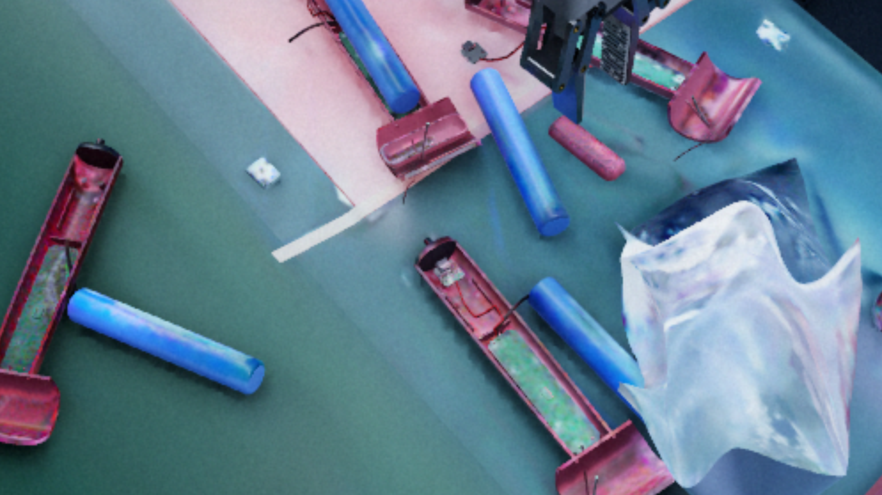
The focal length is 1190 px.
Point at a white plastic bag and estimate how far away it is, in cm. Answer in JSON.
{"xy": [740, 412], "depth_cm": 66.6}
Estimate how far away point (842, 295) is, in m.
0.744
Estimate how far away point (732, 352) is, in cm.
67.8
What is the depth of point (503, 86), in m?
0.884
